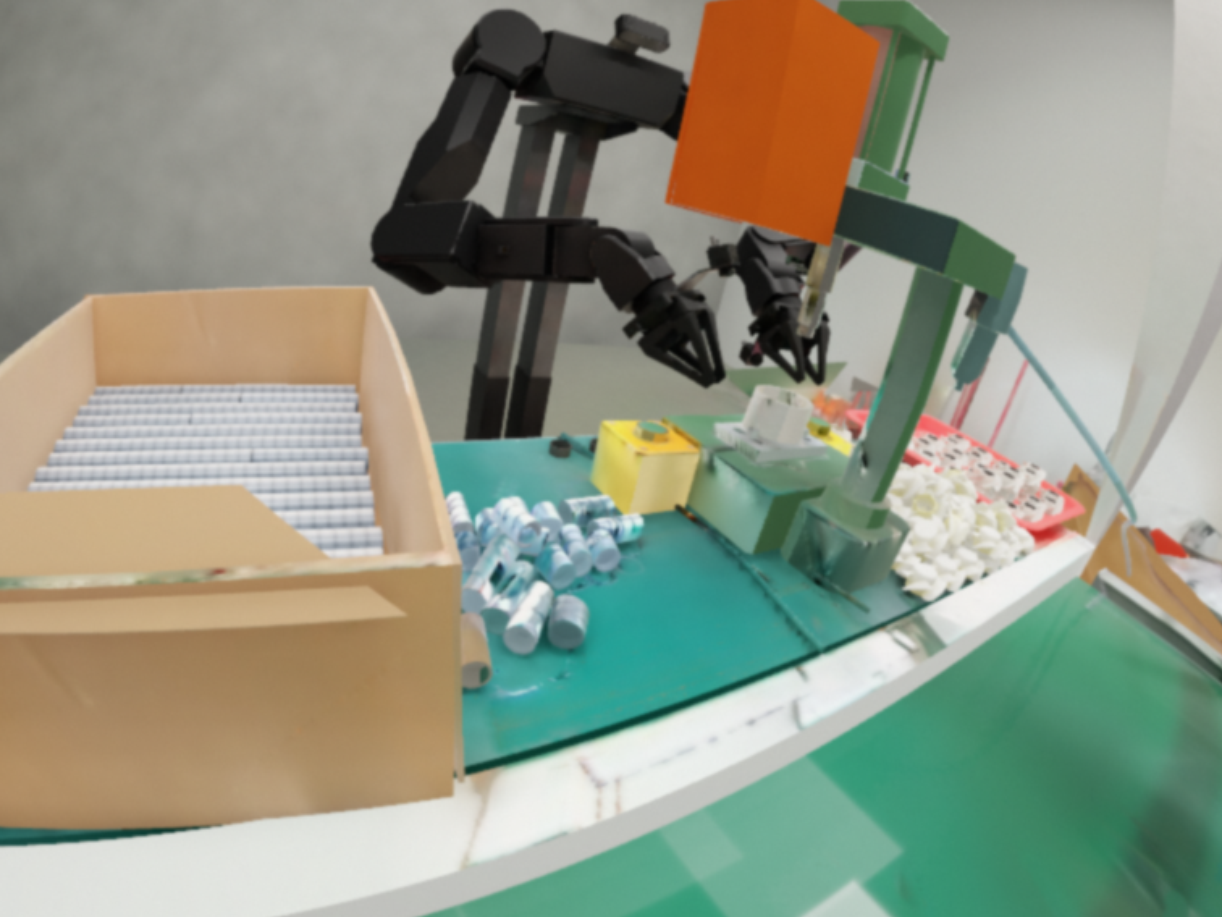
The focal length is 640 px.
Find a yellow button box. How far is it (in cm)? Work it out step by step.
Position in the image: (640, 484)
Opposite edges: (591, 467), (696, 467)
Size in the image = 696 - 591 = 105 px
Real size ≈ 9.3 cm
Distance = focal length · real size / size in the image = 640 · 9.3 / 105 = 56.7 cm
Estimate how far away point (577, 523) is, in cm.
48.2
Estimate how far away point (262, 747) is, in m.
0.20
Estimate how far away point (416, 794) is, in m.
0.24
